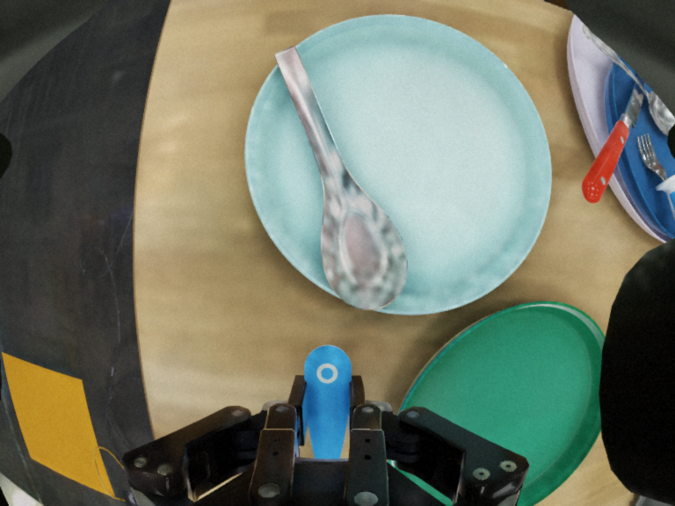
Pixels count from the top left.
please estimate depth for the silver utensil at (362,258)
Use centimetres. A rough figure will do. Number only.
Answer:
18
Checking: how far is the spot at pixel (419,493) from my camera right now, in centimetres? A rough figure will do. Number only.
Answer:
8
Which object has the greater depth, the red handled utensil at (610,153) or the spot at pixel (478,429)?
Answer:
spot at pixel (478,429)
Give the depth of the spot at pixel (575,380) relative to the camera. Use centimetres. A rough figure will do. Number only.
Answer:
20
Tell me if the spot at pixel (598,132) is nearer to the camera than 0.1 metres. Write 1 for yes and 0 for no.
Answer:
0
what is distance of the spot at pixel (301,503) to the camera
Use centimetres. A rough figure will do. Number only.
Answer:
7
